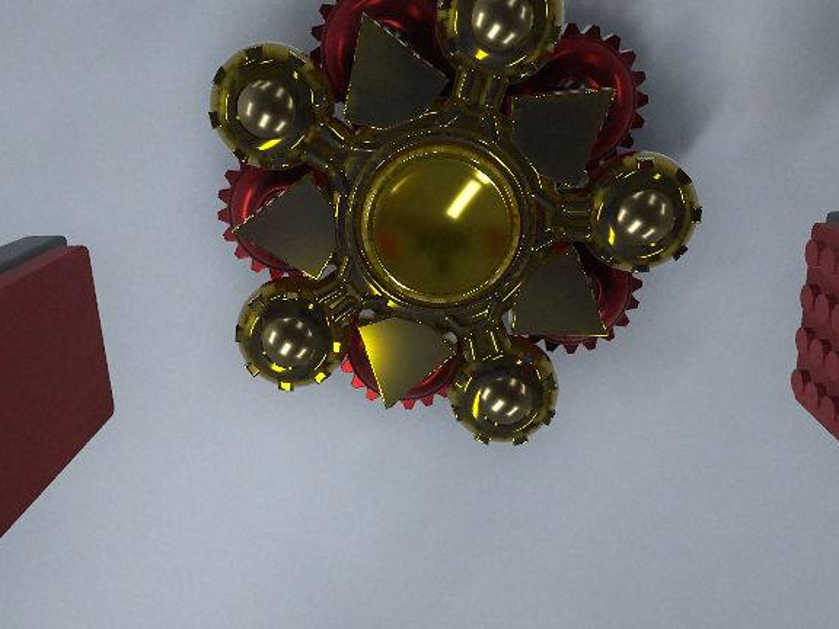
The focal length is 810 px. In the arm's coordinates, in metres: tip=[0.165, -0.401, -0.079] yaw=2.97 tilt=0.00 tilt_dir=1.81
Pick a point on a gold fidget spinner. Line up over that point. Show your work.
Gold fidget spinner: pixel (466, 223)
Going straight down, the gripper lands at: (442, 265)
Error right in the image ≈ 0.004 m
Error up in the image ≈ 0.007 m
Image right, in the arm's axes = (cos(yaw), sin(yaw)) = (cos(2.97), sin(2.97)) = (-0.985, 0.171)
Image up, in the arm's axes = (-sin(yaw), cos(yaw)) = (-0.171, -0.985)
Move = error right × image right + error up × image up = 0.004 × (-0.985, 0.171) + 0.007 × (-0.171, -0.985) = (-0.005, -0.006) m
New position = tip + move = (0.165, -0.401) + (-0.005, -0.006) = (0.160, -0.407) m
Length of the move = √((-0.005)² + (-0.006)²) = 0.008 m
Lined up already (within 0.02 m)? 0.008 < 0.02, so yes
